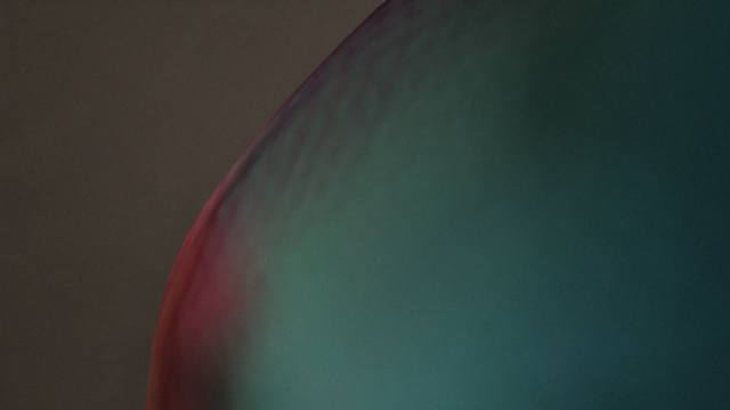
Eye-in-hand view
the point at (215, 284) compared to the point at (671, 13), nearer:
The point at (671, 13).
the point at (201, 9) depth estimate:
19.0 cm.
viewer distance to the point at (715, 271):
4.9 cm.
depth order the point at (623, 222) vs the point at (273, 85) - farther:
The point at (273, 85).
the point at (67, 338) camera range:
16.0 cm.
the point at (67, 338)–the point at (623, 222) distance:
13.5 cm.
